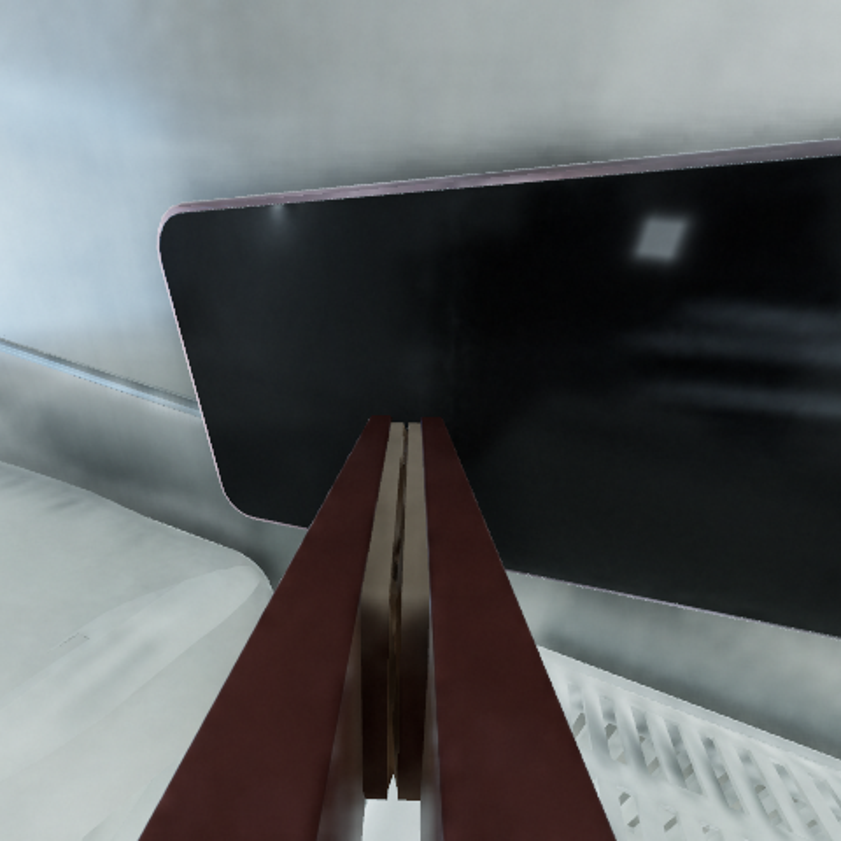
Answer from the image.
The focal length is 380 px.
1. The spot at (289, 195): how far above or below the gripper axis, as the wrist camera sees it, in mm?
47 up
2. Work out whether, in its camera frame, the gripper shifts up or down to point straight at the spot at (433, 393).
up
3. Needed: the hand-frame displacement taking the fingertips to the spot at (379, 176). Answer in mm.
5 to the left, then 51 up, then 21 forward
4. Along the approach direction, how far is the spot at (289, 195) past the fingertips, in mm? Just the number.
14
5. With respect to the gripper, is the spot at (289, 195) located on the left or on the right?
left
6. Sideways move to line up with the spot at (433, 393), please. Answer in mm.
5 to the right
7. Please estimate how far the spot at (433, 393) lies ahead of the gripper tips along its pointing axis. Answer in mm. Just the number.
9
